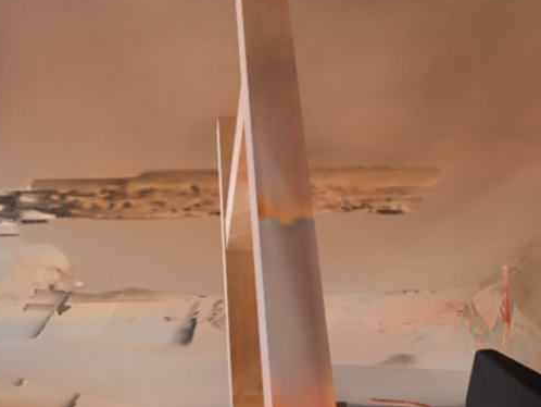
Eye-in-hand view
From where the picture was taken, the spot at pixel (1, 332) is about 5.6 feet away.
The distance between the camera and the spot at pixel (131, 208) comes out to 3.7 feet.
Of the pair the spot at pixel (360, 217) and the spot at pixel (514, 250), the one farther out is the spot at pixel (514, 250).
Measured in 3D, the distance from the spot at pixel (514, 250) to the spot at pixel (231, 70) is 2.9 feet.
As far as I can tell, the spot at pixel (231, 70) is 2.7 feet from the camera.
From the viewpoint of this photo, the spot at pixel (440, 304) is 5.7 feet away.
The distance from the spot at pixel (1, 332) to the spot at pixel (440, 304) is 3.8 feet.
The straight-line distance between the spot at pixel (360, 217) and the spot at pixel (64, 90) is 2.0 feet.
